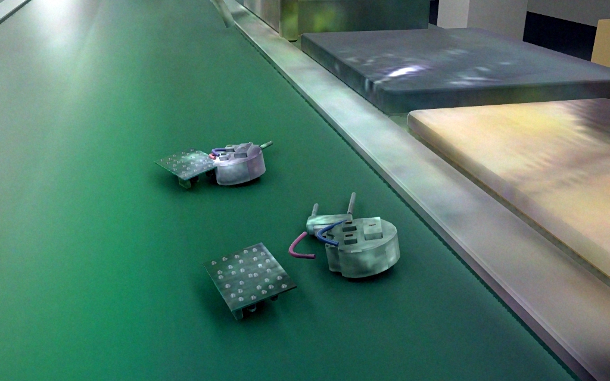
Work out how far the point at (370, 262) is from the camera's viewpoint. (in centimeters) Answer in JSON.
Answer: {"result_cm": 33}
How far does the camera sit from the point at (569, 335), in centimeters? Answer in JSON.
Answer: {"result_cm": 28}
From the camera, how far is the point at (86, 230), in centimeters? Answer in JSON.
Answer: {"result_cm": 39}
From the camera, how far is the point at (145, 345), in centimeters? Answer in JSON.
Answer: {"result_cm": 29}
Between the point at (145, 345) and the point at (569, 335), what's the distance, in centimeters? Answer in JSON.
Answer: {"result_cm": 19}
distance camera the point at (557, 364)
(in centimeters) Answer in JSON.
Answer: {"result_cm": 28}
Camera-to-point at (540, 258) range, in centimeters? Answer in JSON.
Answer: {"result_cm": 35}
